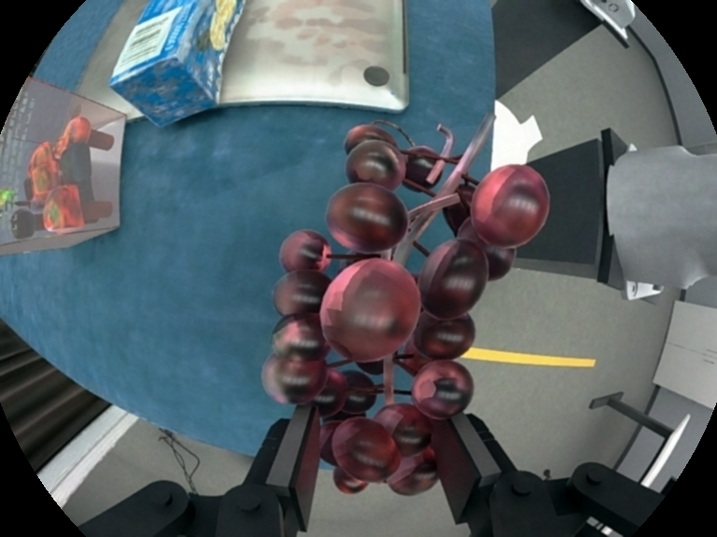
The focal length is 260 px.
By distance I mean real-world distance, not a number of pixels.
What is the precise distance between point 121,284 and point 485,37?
1.148ft

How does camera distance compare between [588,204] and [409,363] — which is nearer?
[409,363]

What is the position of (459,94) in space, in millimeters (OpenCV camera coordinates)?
(72, -124, 149)

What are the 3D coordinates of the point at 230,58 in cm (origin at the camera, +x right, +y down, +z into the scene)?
(-8.3, -13.6, 11.8)

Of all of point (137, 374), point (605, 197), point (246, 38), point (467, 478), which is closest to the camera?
point (467, 478)

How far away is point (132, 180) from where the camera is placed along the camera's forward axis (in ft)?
0.419

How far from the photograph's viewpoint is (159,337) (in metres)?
0.139

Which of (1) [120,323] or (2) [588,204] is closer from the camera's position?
(1) [120,323]

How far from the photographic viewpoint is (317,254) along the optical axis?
0.081 meters

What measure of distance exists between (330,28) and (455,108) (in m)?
0.102

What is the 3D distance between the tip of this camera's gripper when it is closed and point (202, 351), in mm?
129

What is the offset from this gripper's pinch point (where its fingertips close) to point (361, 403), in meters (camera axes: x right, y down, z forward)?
(-0.005, -0.009, 0.009)

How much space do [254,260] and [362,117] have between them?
0.354 feet

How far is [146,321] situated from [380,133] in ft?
0.598

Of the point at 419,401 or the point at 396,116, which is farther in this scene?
the point at 396,116

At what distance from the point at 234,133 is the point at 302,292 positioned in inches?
4.89

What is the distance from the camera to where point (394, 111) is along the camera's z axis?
0.140 meters

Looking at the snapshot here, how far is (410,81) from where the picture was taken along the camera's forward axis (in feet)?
0.475

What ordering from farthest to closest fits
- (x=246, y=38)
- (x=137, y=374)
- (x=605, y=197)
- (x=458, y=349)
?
(x=605, y=197) → (x=137, y=374) → (x=246, y=38) → (x=458, y=349)

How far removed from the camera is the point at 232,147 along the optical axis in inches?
5.36

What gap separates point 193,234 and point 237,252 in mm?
32

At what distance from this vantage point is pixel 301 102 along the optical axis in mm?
132

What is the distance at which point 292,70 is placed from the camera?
125 millimetres

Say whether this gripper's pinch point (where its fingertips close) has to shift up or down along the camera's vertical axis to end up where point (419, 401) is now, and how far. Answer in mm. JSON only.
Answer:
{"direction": "up", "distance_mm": 19}

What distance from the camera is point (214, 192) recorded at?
0.137 m

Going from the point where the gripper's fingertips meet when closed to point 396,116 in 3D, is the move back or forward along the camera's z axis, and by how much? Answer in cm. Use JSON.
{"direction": "forward", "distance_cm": 7.3}

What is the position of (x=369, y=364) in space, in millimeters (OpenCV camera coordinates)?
(4, 32, 83)
